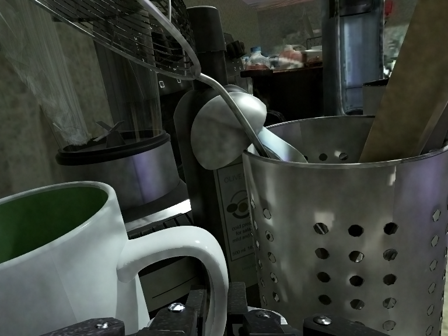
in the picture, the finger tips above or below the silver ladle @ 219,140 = below
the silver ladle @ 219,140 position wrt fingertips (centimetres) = 0.0 right, 8.2 up and 3.7 forward
